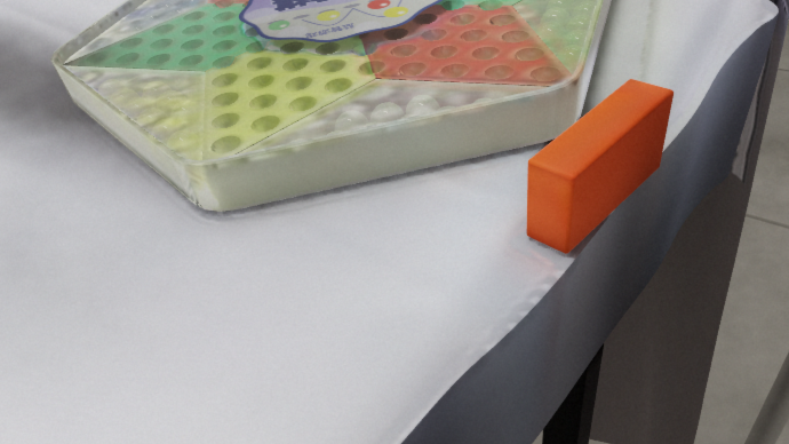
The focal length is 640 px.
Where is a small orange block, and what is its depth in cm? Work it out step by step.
Pixel: (586, 187)
Opposite edges: (527, 227), (671, 90)
Apparent span = √((671 − 527)² + (227 − 90)²) = 199 px
Actual span ≈ 6.2 cm
Depth = focal length × actual span ÷ apparent span = 640 × 6.2 ÷ 199 = 19.9 cm
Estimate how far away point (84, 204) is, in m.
0.256
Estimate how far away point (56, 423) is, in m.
0.181
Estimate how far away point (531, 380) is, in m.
0.215
